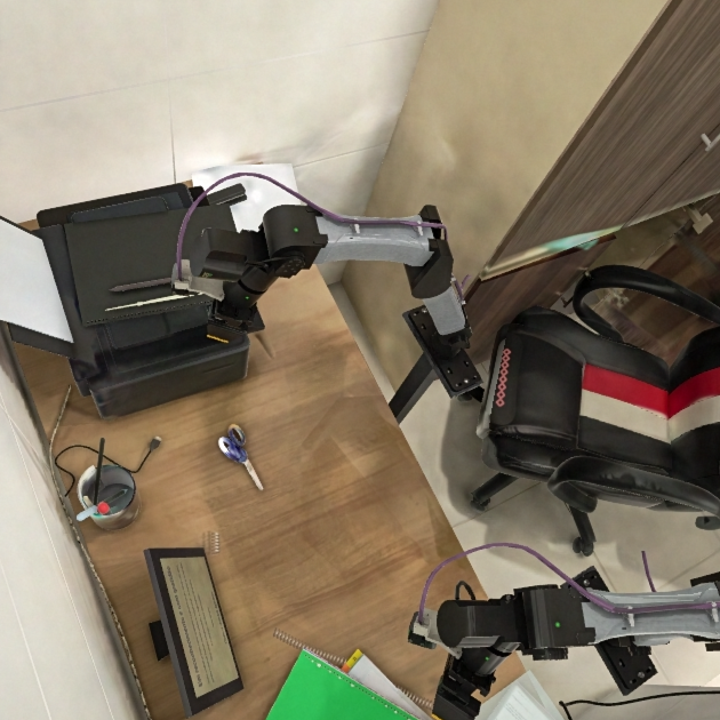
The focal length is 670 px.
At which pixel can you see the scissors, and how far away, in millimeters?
(236, 450), 1221 millimeters

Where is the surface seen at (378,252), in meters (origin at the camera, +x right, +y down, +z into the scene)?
(0.027, -0.154, 0.949)

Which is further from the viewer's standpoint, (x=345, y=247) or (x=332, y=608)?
(x=332, y=608)

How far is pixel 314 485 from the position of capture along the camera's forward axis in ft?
4.050

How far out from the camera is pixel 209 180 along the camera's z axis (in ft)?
4.815

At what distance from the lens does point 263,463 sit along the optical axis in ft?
4.040

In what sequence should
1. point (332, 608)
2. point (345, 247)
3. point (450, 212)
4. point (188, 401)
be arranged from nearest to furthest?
point (345, 247) → point (332, 608) → point (188, 401) → point (450, 212)

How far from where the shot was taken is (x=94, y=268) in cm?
116.6

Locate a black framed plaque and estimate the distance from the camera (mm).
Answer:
[188,647], 957 mm

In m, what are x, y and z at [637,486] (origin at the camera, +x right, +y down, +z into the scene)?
(0.613, 0.279, 1.471)

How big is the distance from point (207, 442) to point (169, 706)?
432mm

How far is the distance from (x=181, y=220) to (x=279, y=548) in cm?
62.7

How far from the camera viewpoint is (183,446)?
3.982ft

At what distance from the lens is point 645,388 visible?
6.239 ft

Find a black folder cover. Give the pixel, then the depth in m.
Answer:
(126,254), 1.190 m

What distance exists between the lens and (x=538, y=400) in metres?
1.794

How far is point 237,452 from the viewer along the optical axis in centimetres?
122.0

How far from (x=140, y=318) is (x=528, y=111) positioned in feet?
2.582

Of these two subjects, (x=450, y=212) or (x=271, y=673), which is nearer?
(x=271, y=673)

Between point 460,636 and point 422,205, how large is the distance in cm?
110.4

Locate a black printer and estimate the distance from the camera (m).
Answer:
[117,376], 1.102 m
